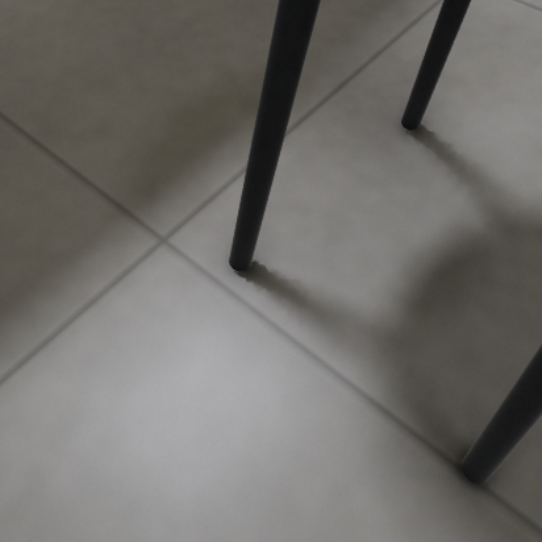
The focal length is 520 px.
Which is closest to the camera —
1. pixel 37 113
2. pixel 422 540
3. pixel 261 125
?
pixel 261 125

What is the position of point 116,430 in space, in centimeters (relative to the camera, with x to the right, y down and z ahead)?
(-12.6, 13.1, 42.7)

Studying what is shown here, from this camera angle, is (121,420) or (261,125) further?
(121,420)

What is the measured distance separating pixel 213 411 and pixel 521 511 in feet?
0.81

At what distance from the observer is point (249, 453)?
0.42 metres

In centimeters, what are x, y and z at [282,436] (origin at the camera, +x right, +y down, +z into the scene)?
(0.9, 13.4, 42.4)

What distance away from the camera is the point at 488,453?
14.26 inches

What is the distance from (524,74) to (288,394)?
1.649 feet

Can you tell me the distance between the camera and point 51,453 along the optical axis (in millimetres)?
419

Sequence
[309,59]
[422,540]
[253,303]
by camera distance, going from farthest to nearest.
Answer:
1. [309,59]
2. [253,303]
3. [422,540]

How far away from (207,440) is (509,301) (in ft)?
0.98

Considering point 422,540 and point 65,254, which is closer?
point 422,540

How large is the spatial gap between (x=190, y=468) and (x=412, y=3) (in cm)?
66.8

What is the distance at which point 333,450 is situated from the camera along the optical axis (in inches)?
16.43

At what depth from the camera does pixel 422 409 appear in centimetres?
43.3

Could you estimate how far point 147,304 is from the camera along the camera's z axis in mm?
487

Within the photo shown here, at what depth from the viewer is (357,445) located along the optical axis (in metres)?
0.42

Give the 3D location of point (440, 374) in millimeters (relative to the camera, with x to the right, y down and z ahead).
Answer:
(145, 89, 449)

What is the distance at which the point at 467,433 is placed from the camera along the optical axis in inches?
16.66

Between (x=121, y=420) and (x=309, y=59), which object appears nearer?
(x=121, y=420)

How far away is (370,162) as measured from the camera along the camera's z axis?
0.57 m

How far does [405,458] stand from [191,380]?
0.611 ft

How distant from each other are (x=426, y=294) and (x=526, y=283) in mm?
97
